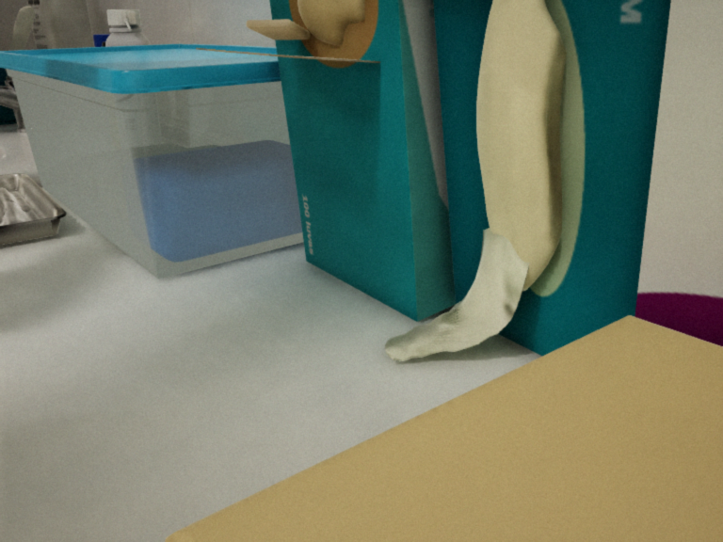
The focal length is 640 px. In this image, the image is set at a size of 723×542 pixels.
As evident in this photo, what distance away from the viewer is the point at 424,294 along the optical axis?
0.351 metres

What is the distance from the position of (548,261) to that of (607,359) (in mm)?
110

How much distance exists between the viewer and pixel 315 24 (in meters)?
0.332

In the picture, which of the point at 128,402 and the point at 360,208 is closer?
the point at 128,402

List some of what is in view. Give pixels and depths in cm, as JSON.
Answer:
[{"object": "metal instrument tray", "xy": [30, 190], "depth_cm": 58.9}]

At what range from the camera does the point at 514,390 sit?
16.6cm

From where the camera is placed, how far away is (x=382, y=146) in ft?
1.078

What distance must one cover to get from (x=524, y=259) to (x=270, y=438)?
13.4 cm

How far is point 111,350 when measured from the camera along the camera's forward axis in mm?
330

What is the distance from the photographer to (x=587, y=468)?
13.6cm

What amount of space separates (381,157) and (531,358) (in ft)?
0.415

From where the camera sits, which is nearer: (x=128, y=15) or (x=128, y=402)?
(x=128, y=402)

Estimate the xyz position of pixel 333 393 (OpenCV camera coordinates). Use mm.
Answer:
(-13, 55, 289)

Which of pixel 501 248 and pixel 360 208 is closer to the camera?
pixel 501 248

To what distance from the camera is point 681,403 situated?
15.8 cm

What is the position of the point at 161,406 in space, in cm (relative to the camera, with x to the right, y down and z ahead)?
(-8.8, 5.9, 28.2)

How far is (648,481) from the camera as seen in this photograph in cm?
13.2

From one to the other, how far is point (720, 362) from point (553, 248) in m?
0.109
